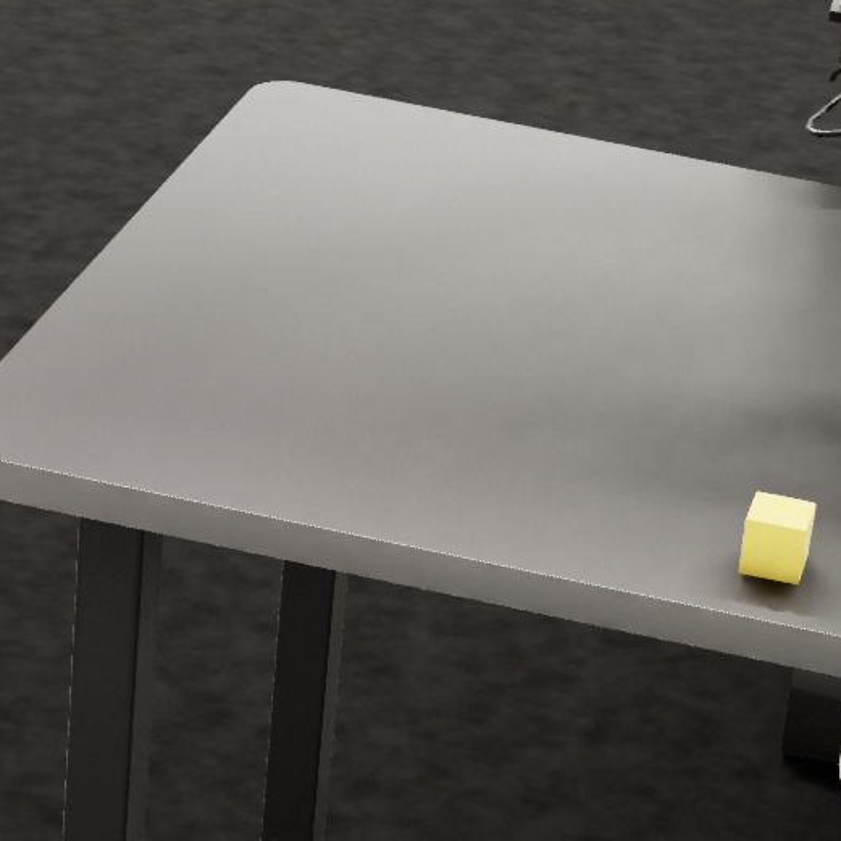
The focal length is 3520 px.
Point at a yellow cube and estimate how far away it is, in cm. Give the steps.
Pixel: (786, 552)
Edge pixels: (768, 579), (784, 497)
Size in the image = √((784 − 768)² + (579 − 497)²) = 84 px
True size ≈ 4.7 cm
Distance = focal length × true size / size in the image = 3520 × 4.7 / 84 = 197.0 cm
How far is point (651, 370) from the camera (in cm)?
217.0
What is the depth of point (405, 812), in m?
2.828
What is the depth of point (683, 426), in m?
2.108
